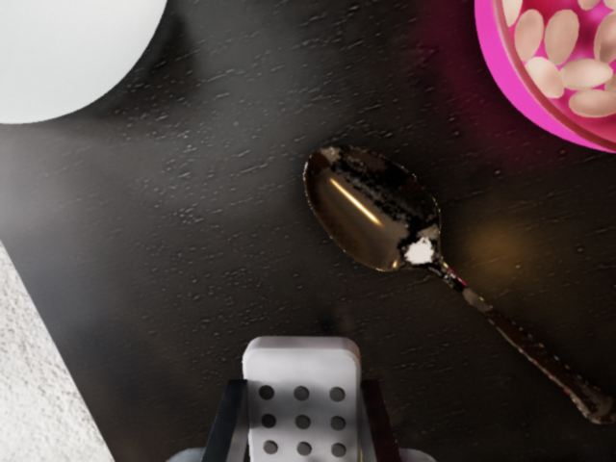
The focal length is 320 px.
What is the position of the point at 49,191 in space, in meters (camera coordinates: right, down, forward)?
(-0.128, -0.020, 0.159)

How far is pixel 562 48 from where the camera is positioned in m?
0.121

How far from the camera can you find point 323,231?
0.503ft

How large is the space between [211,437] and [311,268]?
3.20 inches

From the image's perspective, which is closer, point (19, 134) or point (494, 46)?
point (494, 46)

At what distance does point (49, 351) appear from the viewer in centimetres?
66.3

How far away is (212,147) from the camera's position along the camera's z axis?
149 mm

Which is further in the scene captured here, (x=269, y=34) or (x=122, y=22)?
(x=269, y=34)

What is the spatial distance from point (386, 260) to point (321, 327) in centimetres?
4.9

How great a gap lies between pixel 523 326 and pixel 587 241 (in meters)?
0.049

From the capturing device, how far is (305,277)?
15.9 cm

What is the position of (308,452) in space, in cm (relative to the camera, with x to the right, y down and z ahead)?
(0.0, 8.4, 12.1)

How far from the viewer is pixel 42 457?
0.726 m

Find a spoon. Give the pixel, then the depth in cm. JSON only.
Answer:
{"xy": [356, 208], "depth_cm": 14.5}

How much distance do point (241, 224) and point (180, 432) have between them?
129 millimetres

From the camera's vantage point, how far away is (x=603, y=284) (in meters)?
0.149

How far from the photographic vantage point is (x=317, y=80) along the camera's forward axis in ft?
0.457

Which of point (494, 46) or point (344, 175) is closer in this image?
point (494, 46)
